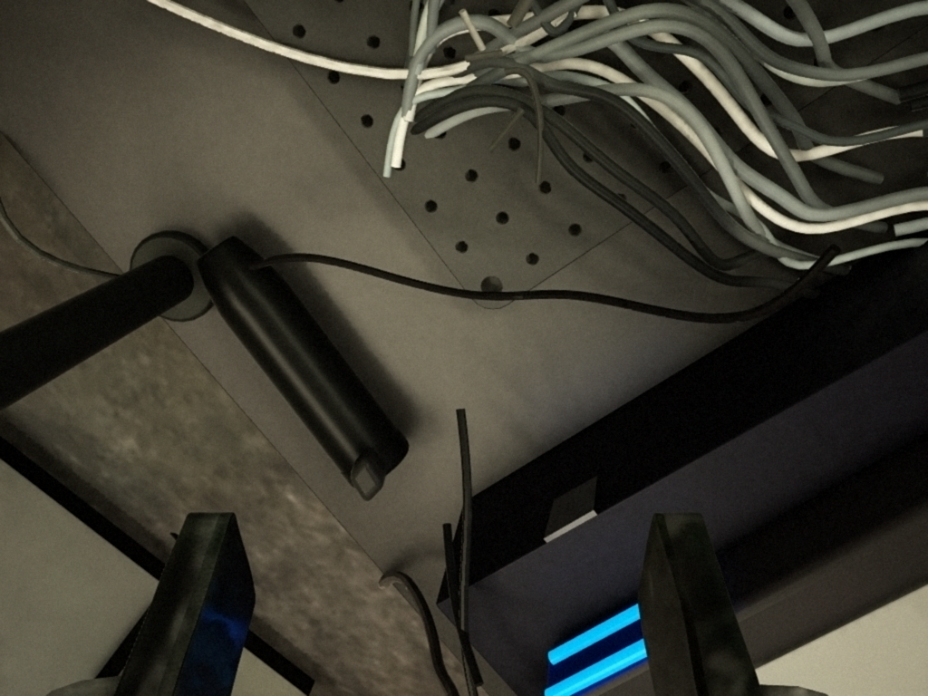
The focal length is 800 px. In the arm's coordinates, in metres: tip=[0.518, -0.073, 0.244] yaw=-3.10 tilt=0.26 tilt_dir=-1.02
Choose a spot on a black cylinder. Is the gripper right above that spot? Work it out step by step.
Black cylinder: pixel (333, 384)
Spot straight below the gripper: (534, 184)
Gap right in the picture: about -0.102 m
Gap up in the picture: about -0.104 m
Picture right, in the arm's axes = (cos(yaw), sin(yaw)) = (cos(-3.10), sin(-3.10)) = (-0.999, -0.042)
Picture up, in the arm's axes = (-sin(yaw), cos(yaw)) = (0.042, -0.999)
Move = gap right * picture right + gap up * picture up = -0.102 * (-0.999, -0.042) + (-0.104) * (0.042, -0.999) = (0.098, 0.108) m
New position = tip + move = (0.518, -0.073) + (0.098, 0.108) = (0.616, 0.035) m
Distance to move = sqrt(0.098^2 + 0.108^2) = 0.146 m
Lined up (within 0.02 m)? 0.146 >= 0.02, so no
